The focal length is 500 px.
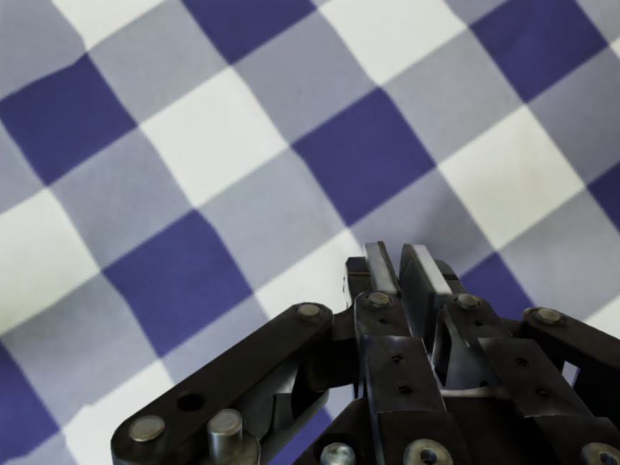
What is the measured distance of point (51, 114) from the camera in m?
0.200

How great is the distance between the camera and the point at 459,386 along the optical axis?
0.378ft

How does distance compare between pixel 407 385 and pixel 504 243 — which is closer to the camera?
pixel 407 385

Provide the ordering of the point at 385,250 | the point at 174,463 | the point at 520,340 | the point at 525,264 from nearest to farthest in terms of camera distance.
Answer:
the point at 174,463 → the point at 520,340 → the point at 385,250 → the point at 525,264

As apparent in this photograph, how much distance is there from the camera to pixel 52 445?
18.3cm

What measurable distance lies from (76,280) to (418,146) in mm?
141

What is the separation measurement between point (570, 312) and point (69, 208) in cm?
19.5

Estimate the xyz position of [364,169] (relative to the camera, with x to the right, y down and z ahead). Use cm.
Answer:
(2.1, -2.5, 19.5)

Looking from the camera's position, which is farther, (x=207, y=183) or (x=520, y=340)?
(x=207, y=183)

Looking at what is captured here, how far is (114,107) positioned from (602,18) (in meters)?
0.200

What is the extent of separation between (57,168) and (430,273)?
14.9cm

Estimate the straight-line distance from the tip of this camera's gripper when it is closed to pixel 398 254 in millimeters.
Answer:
20

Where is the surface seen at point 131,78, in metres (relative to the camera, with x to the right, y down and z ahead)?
(-0.072, -0.062, 0.201)

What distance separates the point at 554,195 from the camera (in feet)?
0.630

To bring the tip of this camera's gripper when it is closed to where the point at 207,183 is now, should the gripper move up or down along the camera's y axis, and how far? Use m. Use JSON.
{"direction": "up", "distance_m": 0.032}

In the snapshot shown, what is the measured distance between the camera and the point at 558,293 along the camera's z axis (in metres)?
0.187

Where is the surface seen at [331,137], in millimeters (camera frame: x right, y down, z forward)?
(8, -37, 197)

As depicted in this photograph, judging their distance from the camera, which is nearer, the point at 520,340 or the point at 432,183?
the point at 520,340

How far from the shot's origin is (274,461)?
18.1 centimetres

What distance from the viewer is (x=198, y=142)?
197mm

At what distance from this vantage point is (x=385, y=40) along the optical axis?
202mm

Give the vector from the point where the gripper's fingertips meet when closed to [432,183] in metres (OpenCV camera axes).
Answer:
(0.020, -0.031, 0.022)

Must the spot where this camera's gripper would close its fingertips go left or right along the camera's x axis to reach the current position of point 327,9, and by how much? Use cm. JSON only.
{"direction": "left", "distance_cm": 2.0}

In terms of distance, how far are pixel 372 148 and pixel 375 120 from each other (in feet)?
0.037

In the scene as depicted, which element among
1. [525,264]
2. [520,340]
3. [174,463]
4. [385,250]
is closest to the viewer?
[174,463]

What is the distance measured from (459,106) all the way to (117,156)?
136 millimetres

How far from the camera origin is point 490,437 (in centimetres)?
8.7
